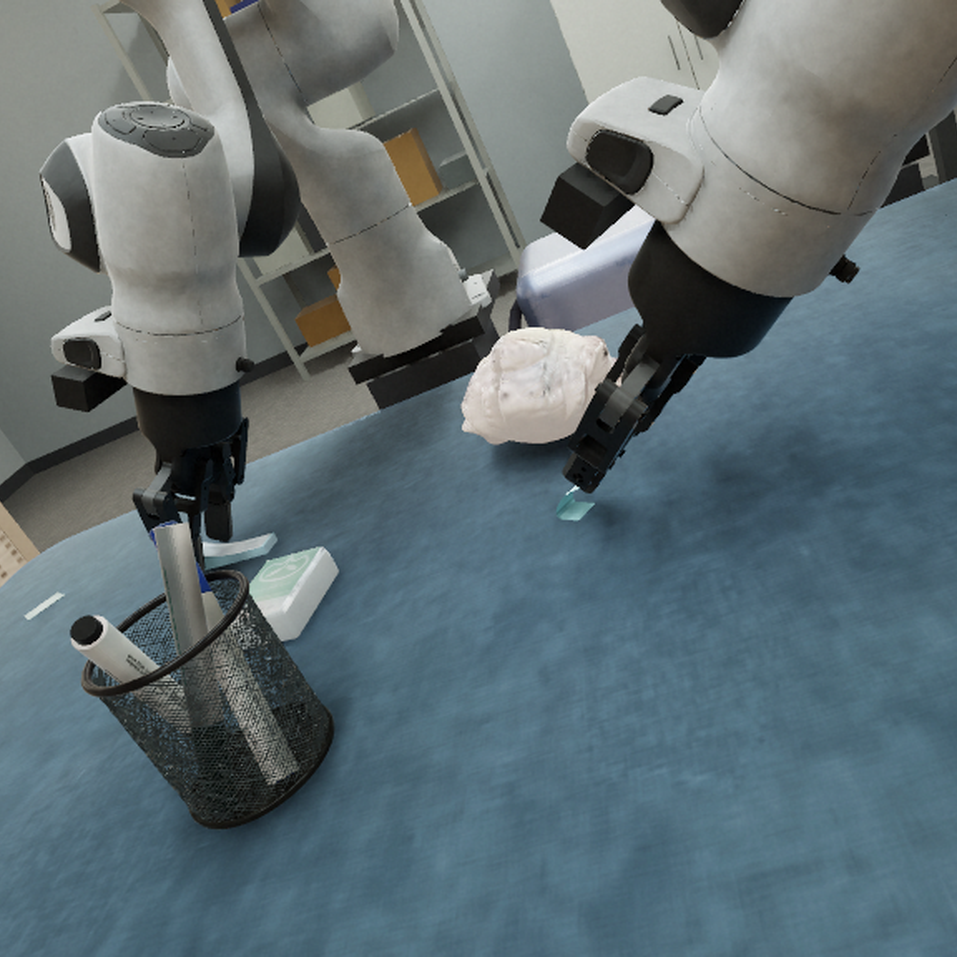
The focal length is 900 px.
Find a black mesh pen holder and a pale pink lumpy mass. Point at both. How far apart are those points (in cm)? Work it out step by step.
Black mesh pen holder: pixel (253, 798), depth ≈ 45.0 cm
Pale pink lumpy mass: pixel (530, 401), depth ≈ 61.5 cm
Difference in the image plane ≈ 25.7 cm
Depth difference = 61.5 − 45.0 = 16.5 cm
Distance = √(difference in the image plane² + depth difference²) = √(25.7² + 16.5²) = 30.5 cm
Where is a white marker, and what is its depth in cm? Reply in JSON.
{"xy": [130, 660], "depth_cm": 39.9}
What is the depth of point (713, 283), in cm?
39.5
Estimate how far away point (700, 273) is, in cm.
39.5
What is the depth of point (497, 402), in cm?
63.3
